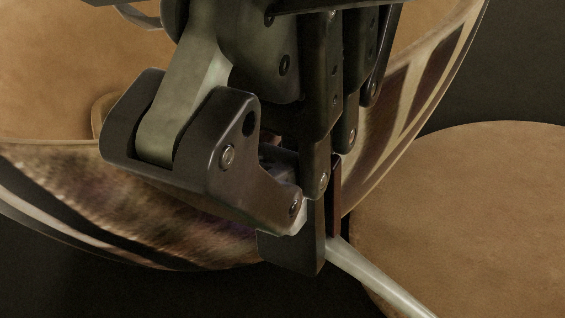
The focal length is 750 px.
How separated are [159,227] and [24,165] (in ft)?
0.20

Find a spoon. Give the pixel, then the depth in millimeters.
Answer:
(372, 280), 240 millimeters

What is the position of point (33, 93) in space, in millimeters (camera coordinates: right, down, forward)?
(-152, -40, 453)

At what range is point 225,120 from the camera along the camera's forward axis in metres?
0.15

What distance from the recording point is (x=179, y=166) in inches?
5.76

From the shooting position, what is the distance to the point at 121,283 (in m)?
0.41

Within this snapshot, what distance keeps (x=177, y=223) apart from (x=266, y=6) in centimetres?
15.6

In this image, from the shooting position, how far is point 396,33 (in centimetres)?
43.8

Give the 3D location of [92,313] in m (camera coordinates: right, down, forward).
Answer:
(-0.101, 0.082, 0.396)

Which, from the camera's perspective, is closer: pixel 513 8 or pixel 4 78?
pixel 4 78

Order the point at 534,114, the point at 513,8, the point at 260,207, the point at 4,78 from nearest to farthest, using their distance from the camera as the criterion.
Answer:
the point at 260,207
the point at 4,78
the point at 534,114
the point at 513,8

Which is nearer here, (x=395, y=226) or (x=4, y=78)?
(x=395, y=226)

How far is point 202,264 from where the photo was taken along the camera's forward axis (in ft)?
1.16

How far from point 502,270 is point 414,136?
0.09 metres

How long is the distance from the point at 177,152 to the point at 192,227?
0.512 feet

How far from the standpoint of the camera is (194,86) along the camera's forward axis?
0.15 metres

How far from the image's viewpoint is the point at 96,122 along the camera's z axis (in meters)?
0.45

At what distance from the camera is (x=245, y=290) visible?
39.6cm
